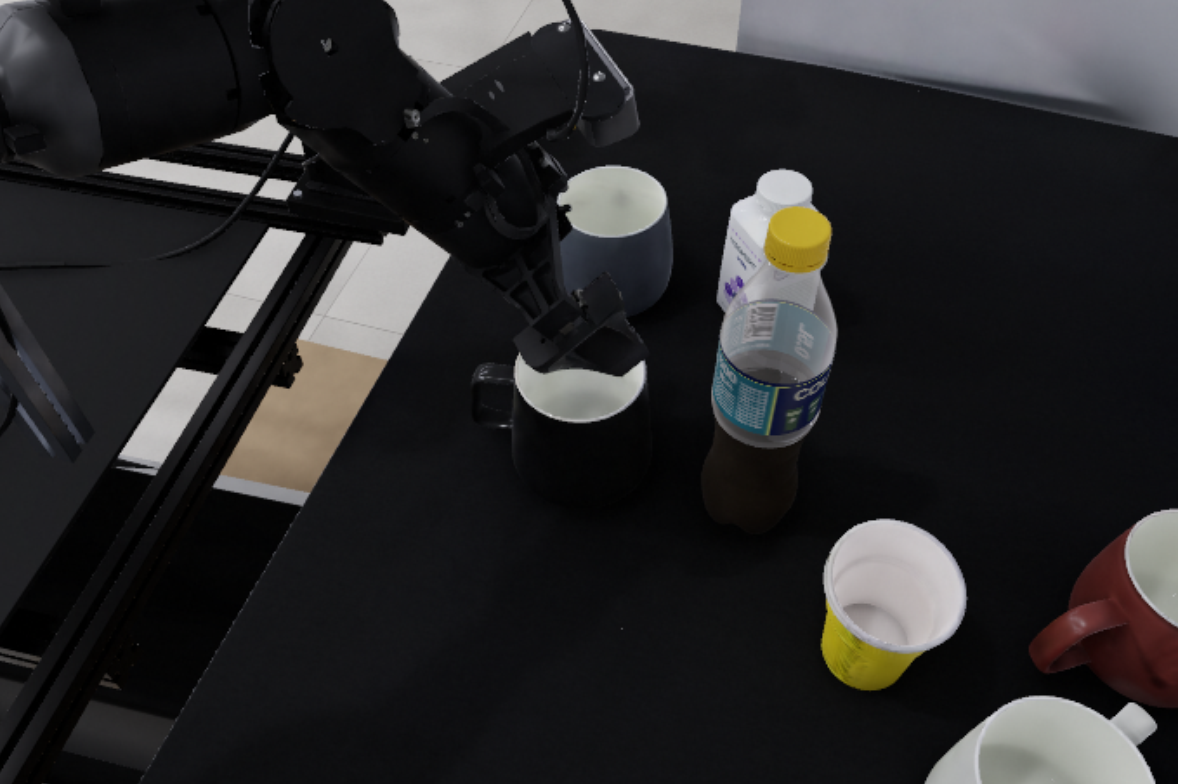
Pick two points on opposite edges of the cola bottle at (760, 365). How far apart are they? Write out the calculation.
Real size ≈ 6.2 cm
Edge pixels: (716, 355), (827, 382)
Size in pixels = √((827 - 716)² + (382 - 355)²) = 114 px
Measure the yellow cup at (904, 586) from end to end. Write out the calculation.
Real size ≈ 7.2 cm
Edge pixels: (827, 586), (966, 586)
Size in pixels = 966 - 827 = 139 px
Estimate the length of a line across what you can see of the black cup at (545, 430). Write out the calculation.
Real size ≈ 11.5 cm
Edge pixels: (482, 426), (652, 438)
Size in pixels = √((652 - 482)² + (438 - 426)²) = 170 px
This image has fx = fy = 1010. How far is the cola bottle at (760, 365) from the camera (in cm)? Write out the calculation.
Distance from the camera = focal length · real size / size in pixels = 1010 · 6.2 / 114 = 54.9 cm
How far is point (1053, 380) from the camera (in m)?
0.736
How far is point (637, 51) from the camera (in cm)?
101.5
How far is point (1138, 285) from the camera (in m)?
0.800
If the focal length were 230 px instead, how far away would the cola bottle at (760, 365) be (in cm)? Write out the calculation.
Distance from the camera = focal length · real size / size in pixels = 230 · 6.2 / 114 = 12.5 cm
